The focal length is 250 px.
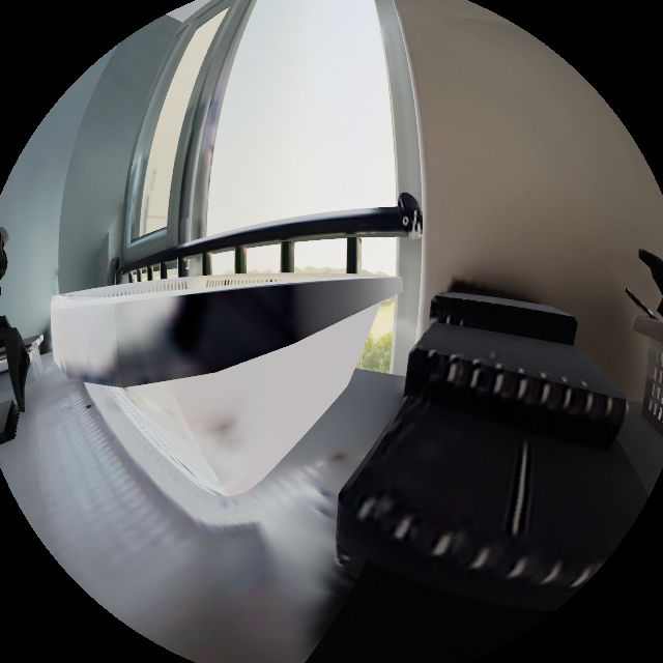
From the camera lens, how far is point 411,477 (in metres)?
0.071

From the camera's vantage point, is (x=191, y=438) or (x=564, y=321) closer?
(x=191, y=438)

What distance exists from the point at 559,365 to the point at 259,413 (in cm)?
15.6

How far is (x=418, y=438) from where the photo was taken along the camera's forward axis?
3.60 inches

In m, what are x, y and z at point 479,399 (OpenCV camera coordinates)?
(0.071, 0.033, 0.101)

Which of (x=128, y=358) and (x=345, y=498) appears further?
(x=345, y=498)

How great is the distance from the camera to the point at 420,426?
0.328 feet

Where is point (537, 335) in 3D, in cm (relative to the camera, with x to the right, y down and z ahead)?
(16.0, 0.3, 14.5)

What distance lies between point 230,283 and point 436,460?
1.283 feet

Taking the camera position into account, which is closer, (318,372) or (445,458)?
(445,458)

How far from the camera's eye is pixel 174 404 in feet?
0.203

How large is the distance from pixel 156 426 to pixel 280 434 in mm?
71

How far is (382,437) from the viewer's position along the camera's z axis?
9.5 cm

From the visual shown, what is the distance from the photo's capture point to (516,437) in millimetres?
82

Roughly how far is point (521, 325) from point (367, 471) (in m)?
0.165

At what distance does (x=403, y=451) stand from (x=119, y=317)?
96mm

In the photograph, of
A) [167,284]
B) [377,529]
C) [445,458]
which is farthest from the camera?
[167,284]

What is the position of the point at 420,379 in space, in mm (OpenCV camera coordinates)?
(47, 25, 123)

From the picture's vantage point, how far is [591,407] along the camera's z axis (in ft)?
0.199

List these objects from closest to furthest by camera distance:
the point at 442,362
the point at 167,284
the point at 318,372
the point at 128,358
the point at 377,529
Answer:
1. the point at 128,358
2. the point at 377,529
3. the point at 442,362
4. the point at 318,372
5. the point at 167,284

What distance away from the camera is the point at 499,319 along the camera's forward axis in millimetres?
162

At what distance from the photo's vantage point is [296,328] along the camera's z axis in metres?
0.060
